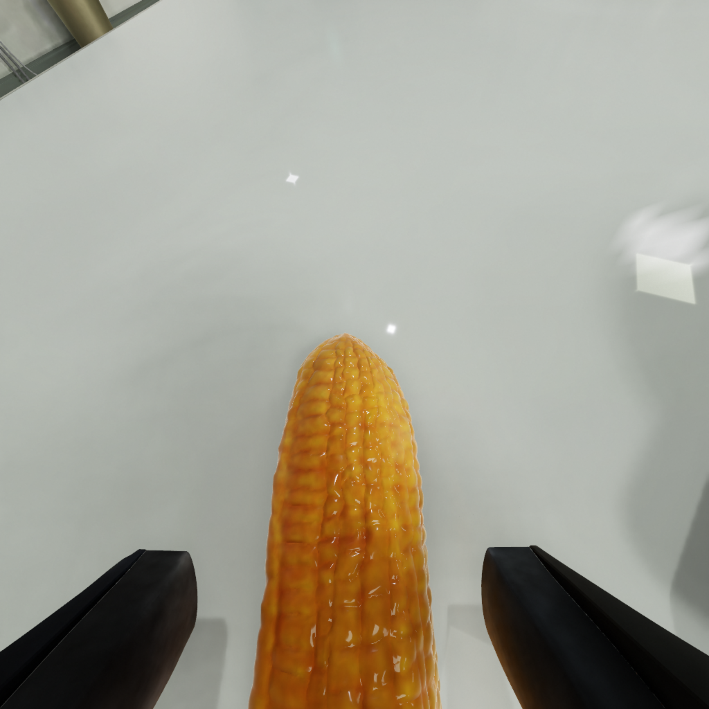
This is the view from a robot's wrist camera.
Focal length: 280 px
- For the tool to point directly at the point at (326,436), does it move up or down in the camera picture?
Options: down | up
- up
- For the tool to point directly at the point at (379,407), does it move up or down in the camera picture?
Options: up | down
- up
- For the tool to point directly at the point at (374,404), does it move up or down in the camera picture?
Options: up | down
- up
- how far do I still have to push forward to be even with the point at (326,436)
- 0.6 cm
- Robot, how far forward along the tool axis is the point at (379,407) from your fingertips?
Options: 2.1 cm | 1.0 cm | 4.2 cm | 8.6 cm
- 1.0 cm
